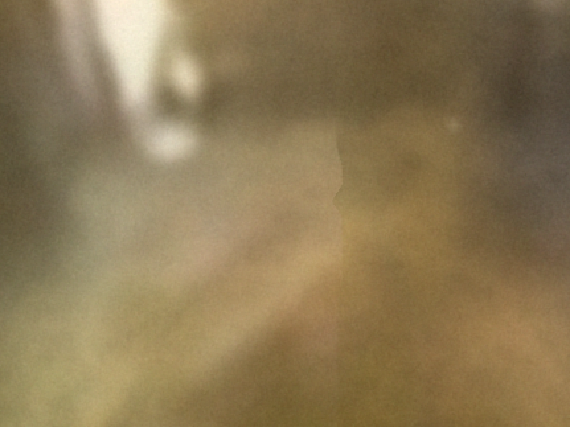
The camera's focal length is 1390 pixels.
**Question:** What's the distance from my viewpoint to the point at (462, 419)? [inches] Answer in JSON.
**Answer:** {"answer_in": 4}

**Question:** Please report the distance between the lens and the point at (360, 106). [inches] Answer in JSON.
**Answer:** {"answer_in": 4}

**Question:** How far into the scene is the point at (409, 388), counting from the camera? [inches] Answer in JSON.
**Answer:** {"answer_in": 4}

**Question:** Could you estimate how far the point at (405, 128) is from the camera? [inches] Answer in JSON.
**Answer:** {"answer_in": 4}

